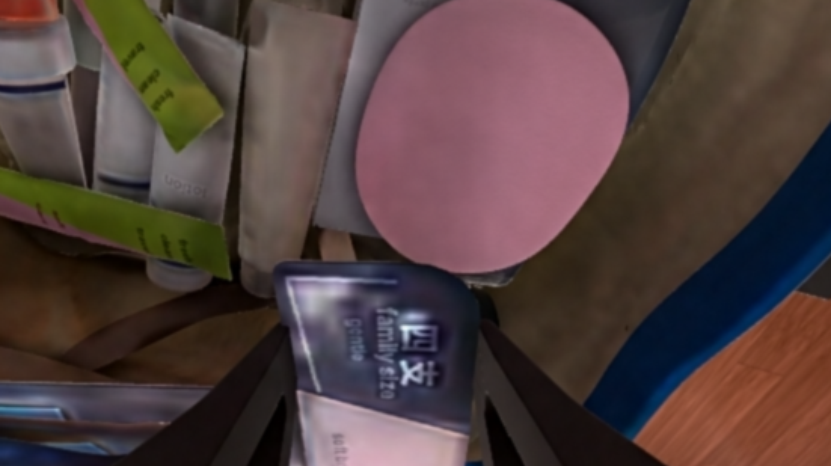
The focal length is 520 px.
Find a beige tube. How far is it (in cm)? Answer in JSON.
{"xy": [285, 70], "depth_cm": 17.6}
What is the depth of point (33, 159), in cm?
19.3
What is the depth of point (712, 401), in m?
1.30
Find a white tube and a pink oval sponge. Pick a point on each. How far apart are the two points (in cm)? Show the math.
White tube: at (42, 145), depth ≈ 18.7 cm
Pink oval sponge: at (510, 165), depth ≈ 17.8 cm
Offset in the image plane ≈ 16.6 cm
Depth offset = 18.7 - 17.8 = 0.9 cm
Straight-line distance = √(offset in the image plane² + depth offset²) = √(16.6² + 0.9²) = 16.6 cm
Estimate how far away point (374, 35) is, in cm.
17.3
